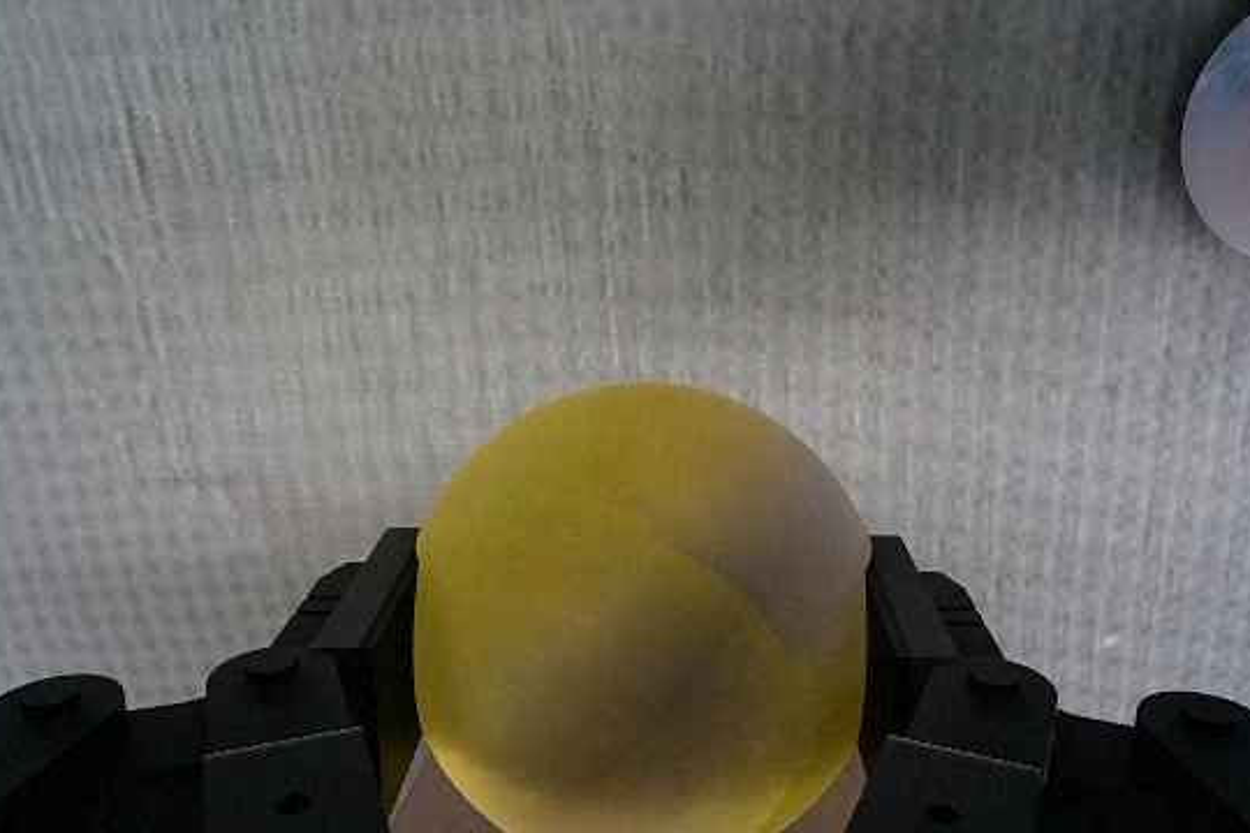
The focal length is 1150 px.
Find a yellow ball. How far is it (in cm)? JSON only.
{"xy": [667, 551], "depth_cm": 12.5}
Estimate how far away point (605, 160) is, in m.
0.28
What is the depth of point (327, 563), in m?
0.32
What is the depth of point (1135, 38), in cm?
27.1
